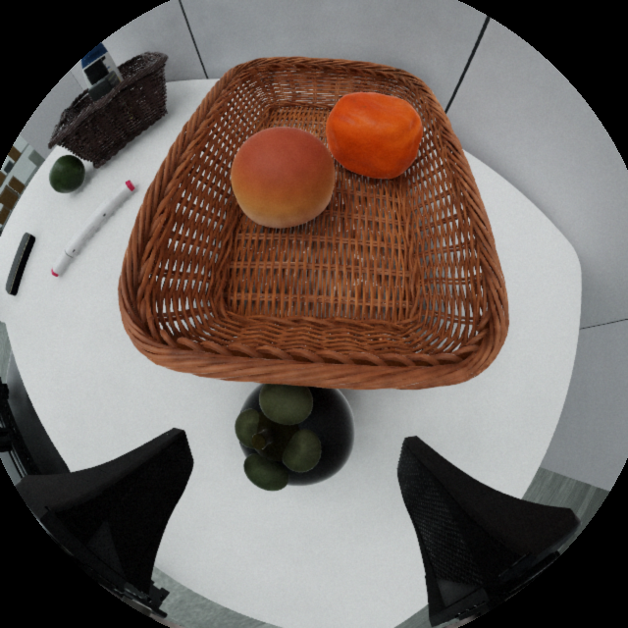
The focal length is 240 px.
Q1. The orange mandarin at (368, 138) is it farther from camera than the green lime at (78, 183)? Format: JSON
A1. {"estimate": false}

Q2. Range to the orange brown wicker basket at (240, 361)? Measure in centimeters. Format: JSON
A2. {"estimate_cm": 8.8}

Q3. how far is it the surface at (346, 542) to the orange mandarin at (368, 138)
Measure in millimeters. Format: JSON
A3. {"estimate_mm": 292}

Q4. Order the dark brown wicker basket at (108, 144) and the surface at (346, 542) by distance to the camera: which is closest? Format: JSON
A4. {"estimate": "surface at (346, 542)"}

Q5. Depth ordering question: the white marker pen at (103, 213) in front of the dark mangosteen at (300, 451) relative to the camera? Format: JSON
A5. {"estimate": false}

